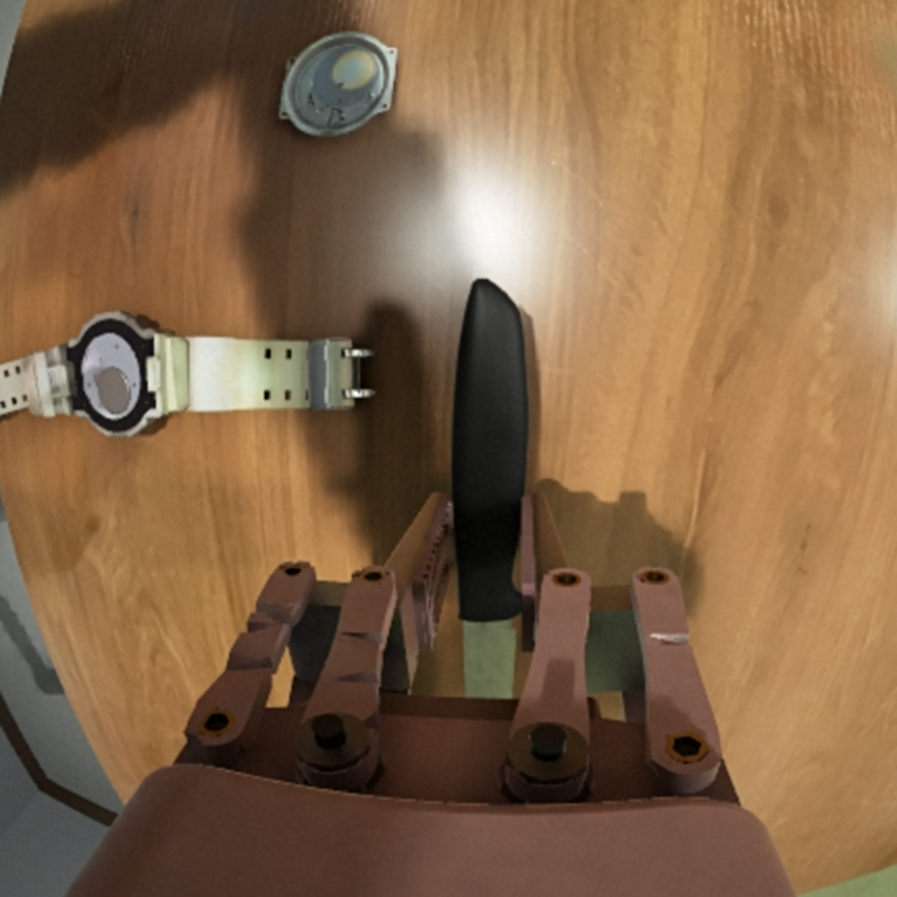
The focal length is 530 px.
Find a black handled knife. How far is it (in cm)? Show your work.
Location: (488, 498)
Endpoints: (451, 487), (524, 490)
Apparent size = √((524 − 451)² + (490 − 487)²) = 73 px
True size ≈ 2.2 cm
Depth = focal length × true size ÷ apparent size = 530 × 2.2 ÷ 73 = 16.0 cm
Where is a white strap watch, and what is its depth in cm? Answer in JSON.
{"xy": [127, 392], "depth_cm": 17.3}
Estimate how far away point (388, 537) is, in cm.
20.6
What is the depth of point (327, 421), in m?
0.193
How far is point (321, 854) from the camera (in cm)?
3.9
